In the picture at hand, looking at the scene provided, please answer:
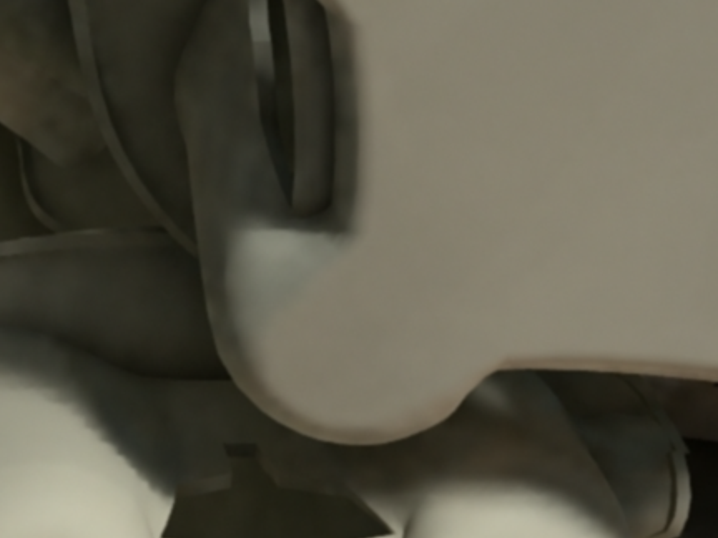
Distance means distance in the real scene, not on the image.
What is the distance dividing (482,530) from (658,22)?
5.4 centimetres

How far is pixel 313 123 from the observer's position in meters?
0.130

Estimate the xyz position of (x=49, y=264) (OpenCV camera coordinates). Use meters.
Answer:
(-0.033, 0.000, 0.189)

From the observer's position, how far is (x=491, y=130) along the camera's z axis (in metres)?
0.123

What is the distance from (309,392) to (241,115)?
0.080 feet

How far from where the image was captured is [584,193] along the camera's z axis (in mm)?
125

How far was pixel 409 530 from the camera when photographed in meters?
0.156

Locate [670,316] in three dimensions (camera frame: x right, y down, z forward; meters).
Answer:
(0.023, 0.003, 0.130)

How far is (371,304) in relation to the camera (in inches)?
5.24

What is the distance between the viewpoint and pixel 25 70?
0.225 metres

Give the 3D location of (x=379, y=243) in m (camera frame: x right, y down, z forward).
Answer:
(0.002, -0.002, 0.130)

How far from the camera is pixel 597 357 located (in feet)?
0.437

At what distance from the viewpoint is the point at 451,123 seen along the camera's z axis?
123 millimetres

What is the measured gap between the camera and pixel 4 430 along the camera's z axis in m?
0.154

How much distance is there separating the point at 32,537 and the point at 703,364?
0.056 metres
